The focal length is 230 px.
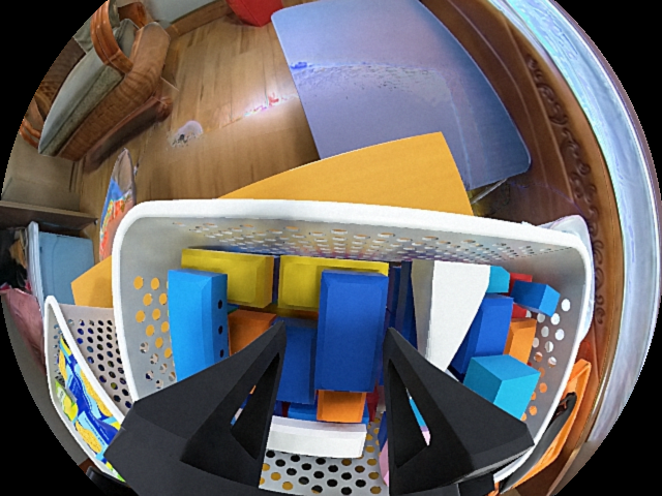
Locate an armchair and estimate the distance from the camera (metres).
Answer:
[142,67], 0.429 metres

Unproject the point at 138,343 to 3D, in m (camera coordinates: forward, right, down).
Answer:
(0.103, -0.125, 0.062)

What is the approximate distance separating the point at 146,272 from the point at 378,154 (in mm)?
211

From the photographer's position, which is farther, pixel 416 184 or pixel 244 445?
pixel 416 184

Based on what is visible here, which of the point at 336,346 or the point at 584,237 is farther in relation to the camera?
the point at 584,237

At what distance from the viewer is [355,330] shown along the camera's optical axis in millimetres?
103

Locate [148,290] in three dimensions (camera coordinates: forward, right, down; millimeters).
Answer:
(116, -120, 28)

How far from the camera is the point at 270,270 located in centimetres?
14.6

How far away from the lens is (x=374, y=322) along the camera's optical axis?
103 mm

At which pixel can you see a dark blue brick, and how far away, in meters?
[340, 318], 0.104 meters

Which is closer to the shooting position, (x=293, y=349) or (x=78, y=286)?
(x=293, y=349)

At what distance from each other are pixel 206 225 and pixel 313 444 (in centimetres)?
16.7

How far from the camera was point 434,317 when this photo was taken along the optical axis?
0.10 m

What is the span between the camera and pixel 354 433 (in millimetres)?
129

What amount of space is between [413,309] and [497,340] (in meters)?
0.06

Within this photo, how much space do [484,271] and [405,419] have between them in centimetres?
7.7

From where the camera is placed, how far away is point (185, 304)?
0.11 meters

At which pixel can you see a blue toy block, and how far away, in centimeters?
(540, 303), 9.4 centimeters

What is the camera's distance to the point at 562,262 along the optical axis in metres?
0.10

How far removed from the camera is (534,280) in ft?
0.43
